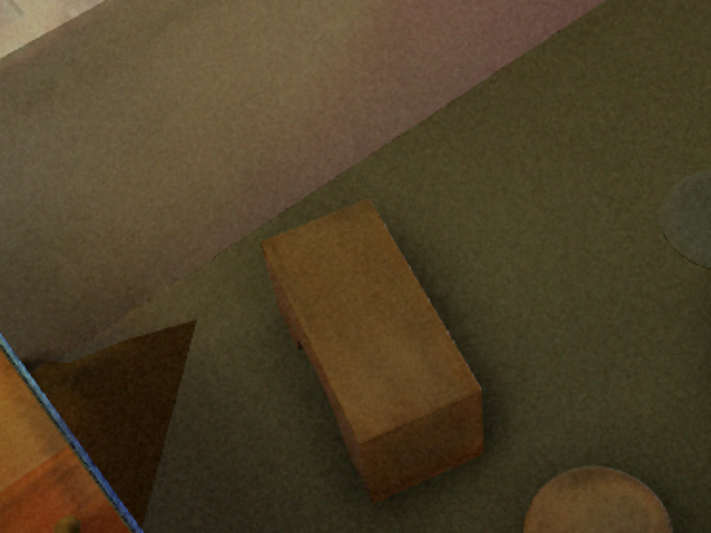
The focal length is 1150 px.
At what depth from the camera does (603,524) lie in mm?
224

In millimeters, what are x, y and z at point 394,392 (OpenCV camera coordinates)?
(8, 27, 246)

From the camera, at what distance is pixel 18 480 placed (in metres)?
0.172

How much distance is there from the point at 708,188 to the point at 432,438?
0.113 meters

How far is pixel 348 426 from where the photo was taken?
246mm

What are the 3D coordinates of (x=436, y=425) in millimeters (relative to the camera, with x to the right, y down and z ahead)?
(18, 34, 247)

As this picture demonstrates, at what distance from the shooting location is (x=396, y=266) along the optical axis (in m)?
0.265

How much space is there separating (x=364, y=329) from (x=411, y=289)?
1.5 cm

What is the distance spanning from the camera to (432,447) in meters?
0.255

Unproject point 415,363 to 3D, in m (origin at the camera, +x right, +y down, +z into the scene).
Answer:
(0.013, 0.021, 0.249)

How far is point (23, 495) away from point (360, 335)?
0.100 m

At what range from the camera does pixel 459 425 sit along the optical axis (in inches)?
9.91

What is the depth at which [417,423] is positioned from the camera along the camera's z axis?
24.3 centimetres

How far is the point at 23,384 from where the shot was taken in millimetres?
183

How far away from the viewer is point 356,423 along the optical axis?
24.2cm
